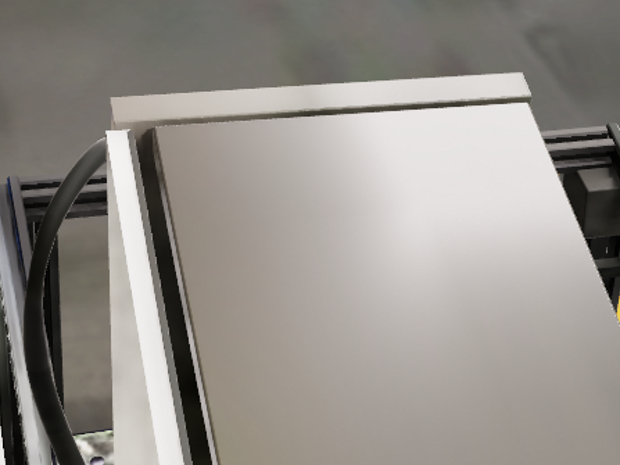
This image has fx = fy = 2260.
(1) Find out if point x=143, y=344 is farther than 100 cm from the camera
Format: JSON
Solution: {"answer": false}
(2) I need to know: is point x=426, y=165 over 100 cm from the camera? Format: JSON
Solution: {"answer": false}
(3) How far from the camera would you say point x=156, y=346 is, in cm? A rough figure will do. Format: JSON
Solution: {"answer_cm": 60}
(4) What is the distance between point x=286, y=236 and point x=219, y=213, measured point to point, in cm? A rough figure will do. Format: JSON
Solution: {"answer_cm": 2}
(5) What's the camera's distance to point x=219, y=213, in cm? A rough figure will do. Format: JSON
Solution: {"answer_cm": 64}
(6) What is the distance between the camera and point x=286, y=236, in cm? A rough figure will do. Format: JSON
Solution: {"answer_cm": 63}
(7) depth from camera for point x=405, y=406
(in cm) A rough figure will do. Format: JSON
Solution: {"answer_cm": 58}
